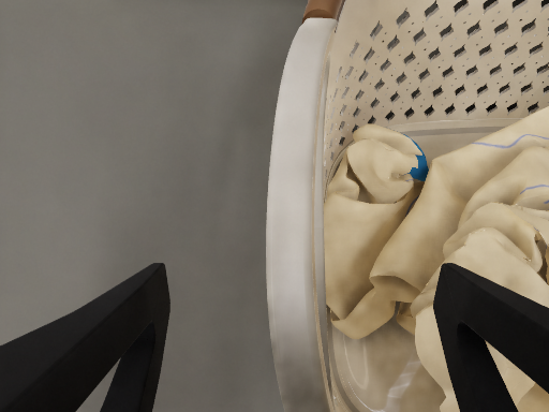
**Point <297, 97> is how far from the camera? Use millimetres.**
Approx. 109 mm.

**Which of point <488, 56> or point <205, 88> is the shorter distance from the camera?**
Point <488, 56>.

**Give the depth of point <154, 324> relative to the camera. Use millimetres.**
Approx. 102 mm.

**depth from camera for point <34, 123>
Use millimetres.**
Approx. 287 mm.

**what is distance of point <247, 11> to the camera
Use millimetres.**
Approx. 308 mm.

